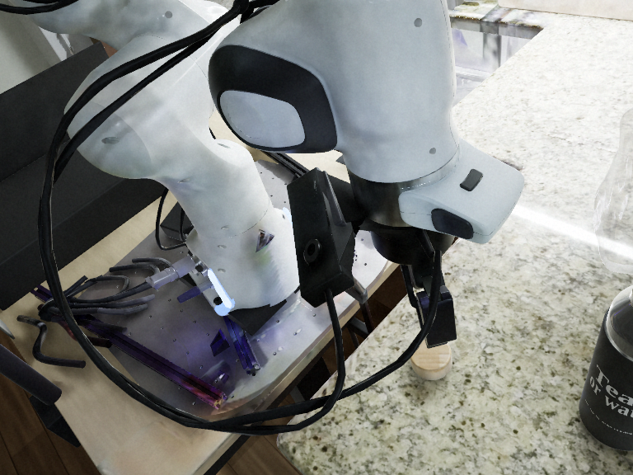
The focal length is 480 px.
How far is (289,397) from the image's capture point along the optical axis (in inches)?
64.04

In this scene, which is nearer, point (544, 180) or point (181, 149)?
point (181, 149)

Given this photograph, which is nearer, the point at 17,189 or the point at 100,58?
the point at 17,189

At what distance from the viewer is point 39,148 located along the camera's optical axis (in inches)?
45.27

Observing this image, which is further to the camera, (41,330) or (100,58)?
(100,58)

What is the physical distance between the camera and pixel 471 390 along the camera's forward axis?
21.43 inches

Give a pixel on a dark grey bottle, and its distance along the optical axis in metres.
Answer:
(626, 412), 0.408 metres

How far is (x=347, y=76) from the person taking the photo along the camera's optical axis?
285 mm

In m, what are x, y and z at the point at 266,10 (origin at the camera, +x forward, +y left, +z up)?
(0.324, 0.033, 0.153)

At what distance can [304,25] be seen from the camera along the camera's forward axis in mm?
285

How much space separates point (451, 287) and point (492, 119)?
1.336 feet

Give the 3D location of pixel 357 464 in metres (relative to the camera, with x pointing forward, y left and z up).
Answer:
(0.521, -0.045, -0.248)

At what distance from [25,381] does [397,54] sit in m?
0.703

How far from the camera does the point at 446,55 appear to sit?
28.5 centimetres

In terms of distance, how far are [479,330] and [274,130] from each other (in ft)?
1.313

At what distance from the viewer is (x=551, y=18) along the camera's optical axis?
1.107 meters

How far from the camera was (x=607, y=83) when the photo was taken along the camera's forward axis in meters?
0.880

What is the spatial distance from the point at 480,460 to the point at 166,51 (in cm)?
47.6
